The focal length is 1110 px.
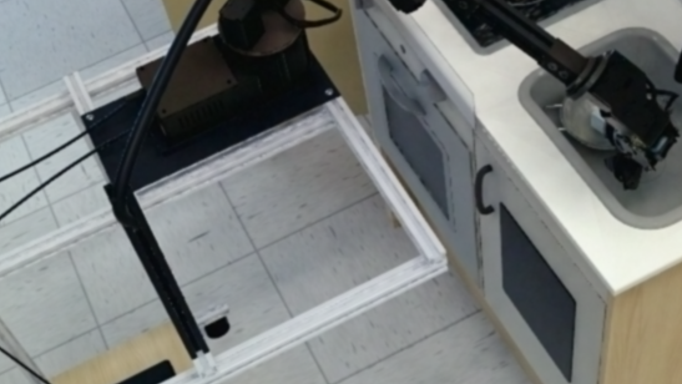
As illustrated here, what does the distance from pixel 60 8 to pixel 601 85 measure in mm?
1683

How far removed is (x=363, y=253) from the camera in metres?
1.951

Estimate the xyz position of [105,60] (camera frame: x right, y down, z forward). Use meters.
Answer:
(-0.493, -0.275, 2.322)

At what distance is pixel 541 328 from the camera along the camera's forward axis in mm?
1380

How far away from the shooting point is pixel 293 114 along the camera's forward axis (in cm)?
126.7

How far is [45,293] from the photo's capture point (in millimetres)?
1992

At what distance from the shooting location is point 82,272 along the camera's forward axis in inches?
79.09

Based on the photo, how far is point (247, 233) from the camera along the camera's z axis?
2010 mm

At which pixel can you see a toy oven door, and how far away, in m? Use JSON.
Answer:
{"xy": [385, 79], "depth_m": 1.470}

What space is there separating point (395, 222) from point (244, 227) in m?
0.277

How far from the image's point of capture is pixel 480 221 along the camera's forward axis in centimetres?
143.1

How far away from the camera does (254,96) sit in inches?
49.49

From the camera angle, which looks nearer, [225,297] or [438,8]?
[438,8]

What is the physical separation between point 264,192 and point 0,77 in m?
0.683

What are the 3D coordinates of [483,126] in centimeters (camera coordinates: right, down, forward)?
(15.5, -7.2, 121.9)

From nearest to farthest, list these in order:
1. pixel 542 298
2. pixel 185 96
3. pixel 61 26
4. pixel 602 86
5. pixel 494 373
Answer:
pixel 602 86 < pixel 185 96 < pixel 542 298 < pixel 494 373 < pixel 61 26

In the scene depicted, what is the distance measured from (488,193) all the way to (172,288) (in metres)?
0.484

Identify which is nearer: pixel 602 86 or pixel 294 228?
pixel 602 86
